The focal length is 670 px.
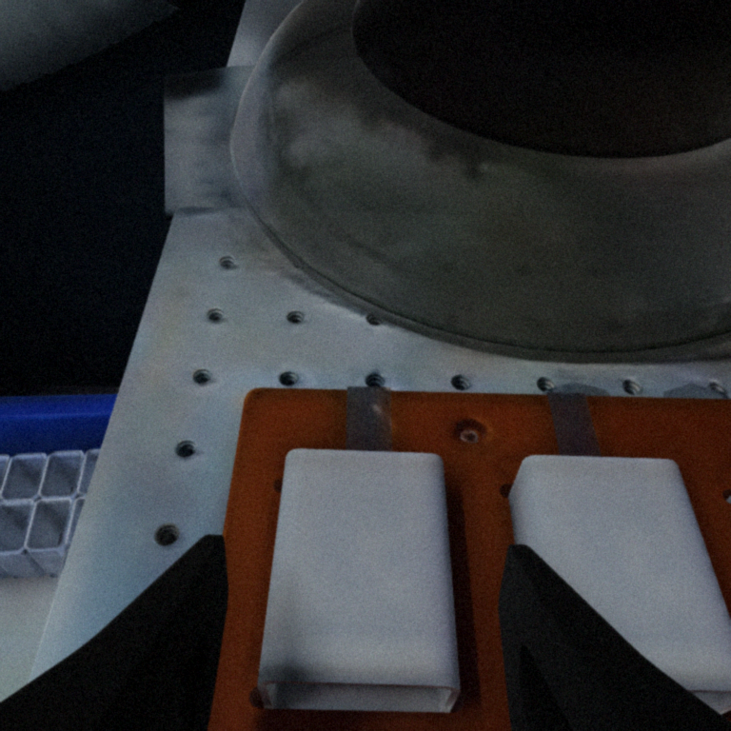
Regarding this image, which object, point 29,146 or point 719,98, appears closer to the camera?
point 719,98

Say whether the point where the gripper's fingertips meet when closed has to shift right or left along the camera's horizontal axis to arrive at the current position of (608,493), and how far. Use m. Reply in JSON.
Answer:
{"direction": "right", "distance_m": 0.049}

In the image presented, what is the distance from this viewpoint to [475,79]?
18.0 cm

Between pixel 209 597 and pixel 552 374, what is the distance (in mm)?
131

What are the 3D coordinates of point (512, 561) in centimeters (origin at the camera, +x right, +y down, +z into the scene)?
(2.2, 3.0, 10.2)

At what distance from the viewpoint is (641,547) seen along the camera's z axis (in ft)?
0.42

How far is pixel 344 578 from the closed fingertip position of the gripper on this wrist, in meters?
0.01

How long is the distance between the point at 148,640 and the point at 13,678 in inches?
16.15

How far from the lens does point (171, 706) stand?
0.09m

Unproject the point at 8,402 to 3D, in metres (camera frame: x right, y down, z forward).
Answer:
(-0.230, 0.024, 0.431)

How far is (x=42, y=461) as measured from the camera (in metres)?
0.46

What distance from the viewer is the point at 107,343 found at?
104.1cm

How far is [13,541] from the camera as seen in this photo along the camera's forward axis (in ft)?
1.46

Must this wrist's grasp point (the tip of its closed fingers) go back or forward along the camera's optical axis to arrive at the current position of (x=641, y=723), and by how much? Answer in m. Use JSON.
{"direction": "back", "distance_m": 0.047}

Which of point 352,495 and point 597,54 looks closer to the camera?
point 352,495

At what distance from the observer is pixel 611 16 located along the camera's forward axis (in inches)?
6.87

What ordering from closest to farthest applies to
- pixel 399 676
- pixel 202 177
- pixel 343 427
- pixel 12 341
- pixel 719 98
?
pixel 399 676
pixel 343 427
pixel 719 98
pixel 202 177
pixel 12 341

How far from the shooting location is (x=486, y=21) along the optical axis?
0.18 meters

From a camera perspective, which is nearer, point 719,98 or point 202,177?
point 719,98

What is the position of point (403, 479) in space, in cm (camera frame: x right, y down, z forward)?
(0.8, 2.3, 13.5)

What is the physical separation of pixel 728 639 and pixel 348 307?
0.13 metres

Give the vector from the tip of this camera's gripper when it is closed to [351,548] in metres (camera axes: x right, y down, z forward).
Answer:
(-0.002, 0.001, 0.017)

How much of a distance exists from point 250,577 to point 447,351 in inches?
3.71

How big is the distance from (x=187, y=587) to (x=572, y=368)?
14.3cm

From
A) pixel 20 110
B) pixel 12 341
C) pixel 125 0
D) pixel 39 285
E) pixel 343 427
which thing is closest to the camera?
pixel 343 427

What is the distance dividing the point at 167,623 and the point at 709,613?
0.10 metres

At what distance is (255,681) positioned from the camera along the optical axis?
0.402 feet
